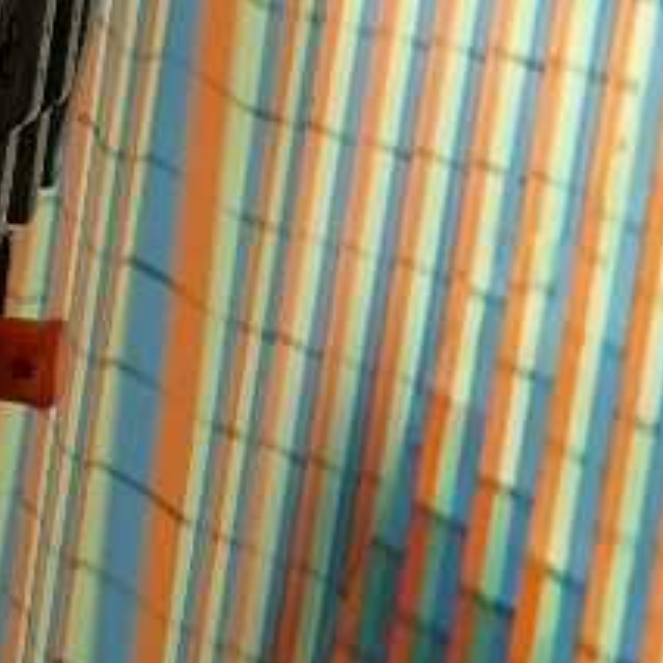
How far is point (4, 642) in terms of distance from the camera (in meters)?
2.632

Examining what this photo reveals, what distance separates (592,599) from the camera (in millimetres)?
2200

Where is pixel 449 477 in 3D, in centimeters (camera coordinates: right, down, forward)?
(4.9, 6.0, 228.9)

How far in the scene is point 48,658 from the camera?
2552 mm

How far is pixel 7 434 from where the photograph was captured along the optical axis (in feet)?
8.623

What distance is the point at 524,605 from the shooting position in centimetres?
224.0

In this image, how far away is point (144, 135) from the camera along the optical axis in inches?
98.15

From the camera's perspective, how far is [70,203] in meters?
2.583

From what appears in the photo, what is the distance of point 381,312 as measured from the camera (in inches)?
91.97

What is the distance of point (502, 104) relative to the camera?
7.424 ft

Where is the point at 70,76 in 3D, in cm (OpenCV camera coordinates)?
(-5.3, -5.2, 111.7)
